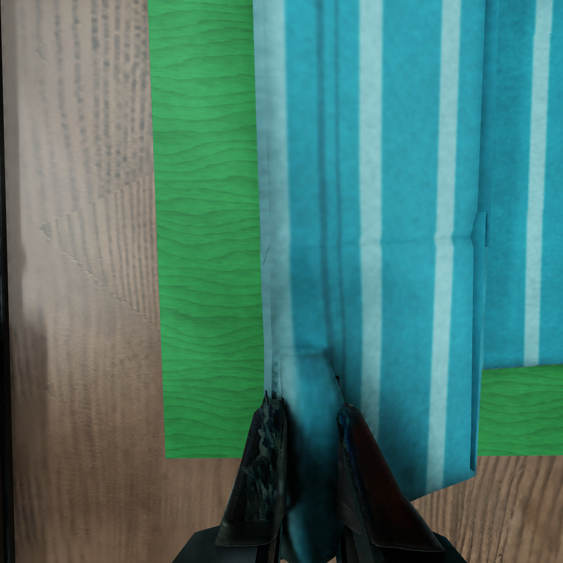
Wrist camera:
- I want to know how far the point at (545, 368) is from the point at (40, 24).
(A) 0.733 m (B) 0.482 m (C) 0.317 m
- (C) 0.317 m
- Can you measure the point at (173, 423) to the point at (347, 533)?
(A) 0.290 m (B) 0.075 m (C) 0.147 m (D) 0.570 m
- (C) 0.147 m
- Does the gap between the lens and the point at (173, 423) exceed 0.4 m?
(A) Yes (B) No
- (B) No
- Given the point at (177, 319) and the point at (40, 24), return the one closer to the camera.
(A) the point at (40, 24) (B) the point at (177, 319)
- (B) the point at (177, 319)
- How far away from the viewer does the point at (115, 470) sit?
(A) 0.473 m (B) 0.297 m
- (B) 0.297 m
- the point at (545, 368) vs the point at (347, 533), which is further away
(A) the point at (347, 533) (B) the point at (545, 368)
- (B) the point at (545, 368)
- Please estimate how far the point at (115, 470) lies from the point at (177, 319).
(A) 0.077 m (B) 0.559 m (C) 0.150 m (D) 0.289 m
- (C) 0.150 m
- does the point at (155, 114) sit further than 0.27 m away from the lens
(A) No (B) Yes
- (A) No
